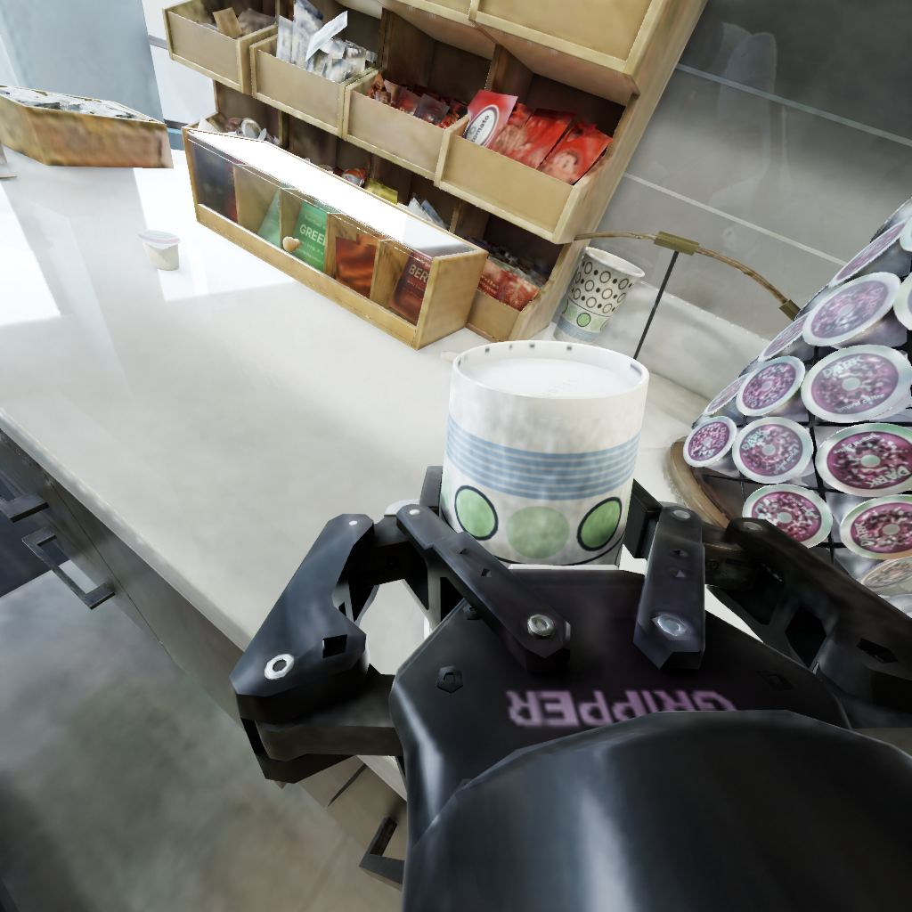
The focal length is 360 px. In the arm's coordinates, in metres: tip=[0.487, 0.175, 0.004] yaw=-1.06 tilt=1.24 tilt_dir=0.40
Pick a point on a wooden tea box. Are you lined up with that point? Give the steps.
Wooden tea box: pixel (403, 253)
Going straight down, the gripper lands at: (479, 540)
Gap right in the picture ~ -0.085 m
Gap up in the picture ~ 0.274 m
Picture right, in the arm's axes = (cos(yaw), sin(yaw)) = (cos(-1.06), sin(-1.06)) = (0.489, -0.872)
Picture up, in the arm's axes = (-sin(yaw), cos(yaw)) = (0.872, 0.489)
Move = gap right * picture right + gap up * picture up = -0.085 * (0.489, -0.872) + 0.274 * (0.872, 0.489) = (0.197, 0.208) m
Target = tip + move = (0.487, 0.175) + (0.197, 0.208) = (0.684, 0.383) m
Length of the move = sqrt(0.197**2 + 0.208**2) = 0.286 m
Lined up (within 0.02 m)? 0.286 >= 0.02, so no
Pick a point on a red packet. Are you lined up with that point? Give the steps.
Red packet: pixel (589, 150)
Going straight down, the gripper lands at: (479, 540)
Gap right in the picture ~ 0.069 m
Gap up in the picture ~ 0.351 m
Picture right, in the arm's axes = (cos(yaw), sin(yaw)) = (cos(-1.06), sin(-1.06)) = (0.489, -0.872)
Picture up, in the arm's axes = (-sin(yaw), cos(yaw)) = (0.872, 0.489)
Move = gap right * picture right + gap up * picture up = 0.069 * (0.489, -0.872) + 0.351 * (0.872, 0.489) = (0.340, 0.111) m
Target = tip + move = (0.487, 0.175) + (0.340, 0.111) = (0.827, 0.286) m
Length of the move = sqrt(0.340**2 + 0.111**2) = 0.358 m
Lined up (within 0.02 m)? 0.358 >= 0.02, so no
